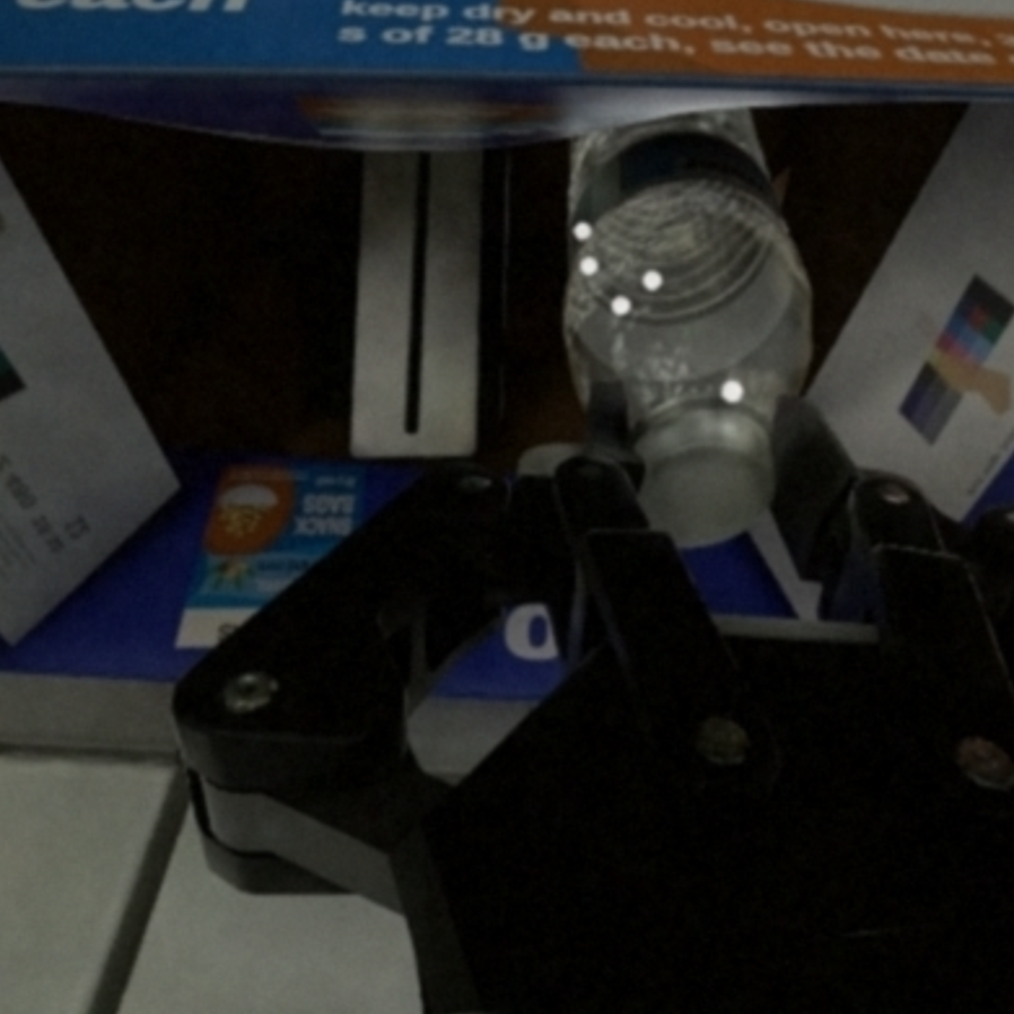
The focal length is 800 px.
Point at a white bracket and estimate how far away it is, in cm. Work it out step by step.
Location: (372, 369)
Endpoints: (358, 302), (479, 304)
Size in pixels = √((479 − 358)² + (304 − 302)²) = 121 px
Physical size ≈ 4.1 cm
Depth = focal length × physical size / size in pixels = 800 × 4.1 / 121 = 27.1 cm
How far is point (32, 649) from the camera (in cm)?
21.3
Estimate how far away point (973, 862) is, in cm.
7.4
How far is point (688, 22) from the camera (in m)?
0.121
